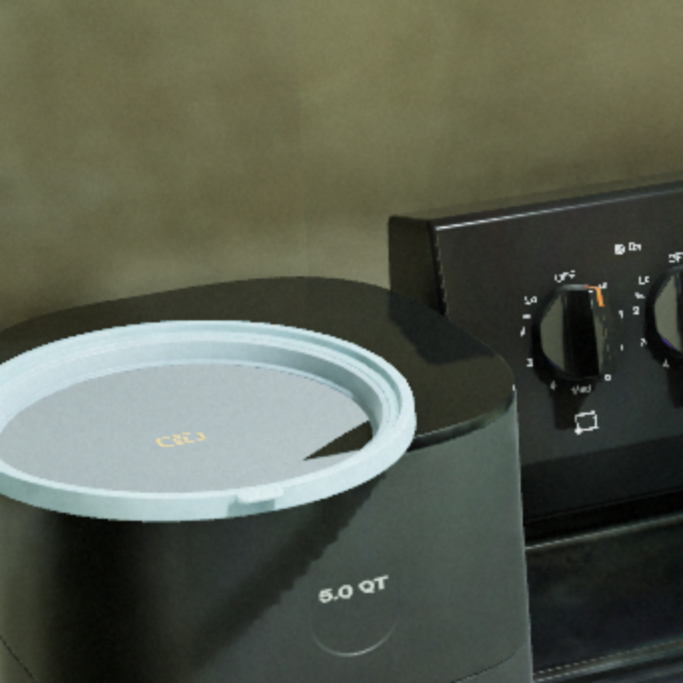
[request] Is the spot at pixel column 83, row 83 located more distant from the camera compared to the spot at pixel column 123, row 647?
[reply] Yes
[request] How much is the distance from the round disc at column 55, row 433 to the spot at pixel column 449, row 271 in meters? A rough figure will do.
[reply] 0.3 metres or so.
[request] Estimate depth: the spot at pixel column 449, row 271. Measure in meters. A rough figure will do.
[reply] Its depth is about 1.4 metres.
[request] From this vantage point, how far off is the round disc at column 55, row 433 in meters? A rough figure will do.
[reply] Somewhere near 1.2 metres.
[request] Now find how far the spot at pixel column 243, row 637 is from the spot at pixel column 413, row 549. Measure in meters. A rough figure will do.
[reply] approx 0.1 metres
[request] Depth to the spot at pixel column 243, row 637, please. Measure in meters. A rough figure will do.
[reply] About 1.2 metres from the camera.
[request] I'm wondering how far the spot at pixel column 123, row 647 is from the spot at pixel column 45, row 129. Measure in meters. A rough figure will do.
[reply] Approximately 0.3 metres.
[request] Of the spot at pixel column 413, row 549 and the spot at pixel column 285, row 55, which is a longer way from the camera?
[reply] The spot at pixel column 285, row 55, I'd say.
